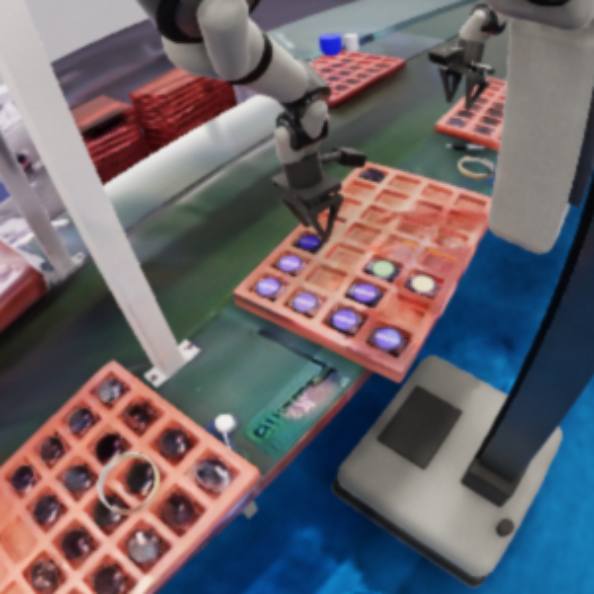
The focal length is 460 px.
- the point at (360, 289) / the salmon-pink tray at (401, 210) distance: 22 cm
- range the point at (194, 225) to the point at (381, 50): 119 cm
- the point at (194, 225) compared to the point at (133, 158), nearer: the point at (194, 225)
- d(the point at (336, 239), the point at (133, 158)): 172 cm
